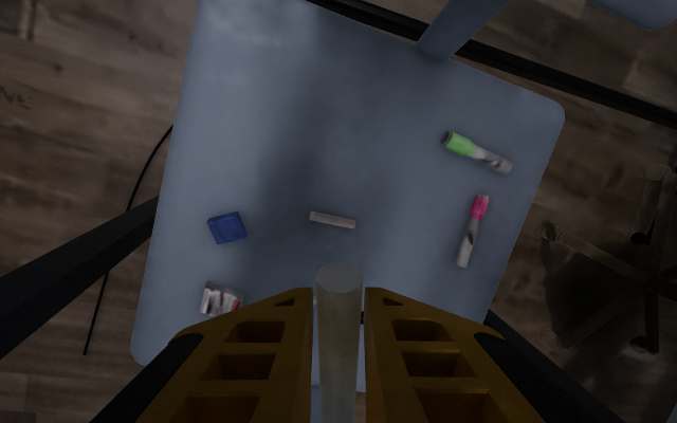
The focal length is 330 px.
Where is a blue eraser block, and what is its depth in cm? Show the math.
Pixel: (233, 228)
Endpoints: (211, 232), (243, 224)
Size in pixels = √((243 - 211)² + (232 - 224)²) = 33 px
Actual size ≈ 3.4 cm
Depth = focal length · actual size / size in pixels = 330 · 3.4 / 33 = 34.0 cm
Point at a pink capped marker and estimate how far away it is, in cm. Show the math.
Pixel: (463, 253)
Endpoints: (460, 266), (475, 219)
Size in pixels = √((475 - 460)² + (266 - 219)²) = 49 px
Actual size ≈ 6.5 cm
Depth = focal length · actual size / size in pixels = 330 · 6.5 / 49 = 43.8 cm
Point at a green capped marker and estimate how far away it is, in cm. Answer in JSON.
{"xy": [505, 165], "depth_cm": 40.0}
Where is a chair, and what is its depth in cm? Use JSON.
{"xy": [645, 283], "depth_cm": 99.7}
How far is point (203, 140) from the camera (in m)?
0.347
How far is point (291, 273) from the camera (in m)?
0.400
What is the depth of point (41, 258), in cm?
36.2
